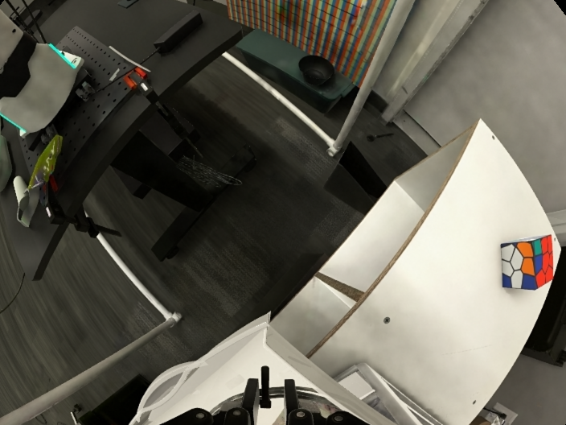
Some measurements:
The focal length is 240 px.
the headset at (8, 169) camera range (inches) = 10.4
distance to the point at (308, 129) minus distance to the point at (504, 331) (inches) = 37.2
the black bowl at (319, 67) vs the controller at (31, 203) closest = controller
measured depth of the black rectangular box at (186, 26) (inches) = 12.0
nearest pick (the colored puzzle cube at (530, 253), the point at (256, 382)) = point at (256, 382)
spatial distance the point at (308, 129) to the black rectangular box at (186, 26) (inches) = 35.2
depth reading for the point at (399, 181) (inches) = 21.0
